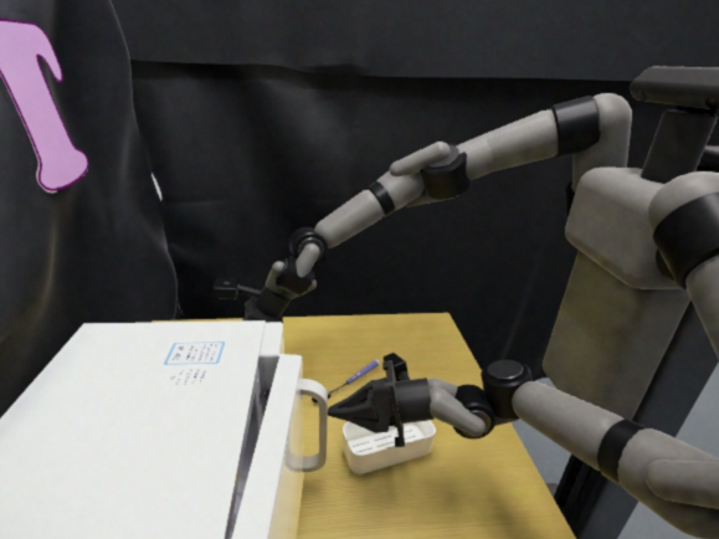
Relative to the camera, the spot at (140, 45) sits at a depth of 1124 millimeters.
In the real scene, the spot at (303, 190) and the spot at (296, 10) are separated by 513 millimeters, point to point.
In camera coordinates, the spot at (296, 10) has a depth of 1118 millimeters.
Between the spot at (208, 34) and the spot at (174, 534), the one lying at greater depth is the spot at (208, 34).
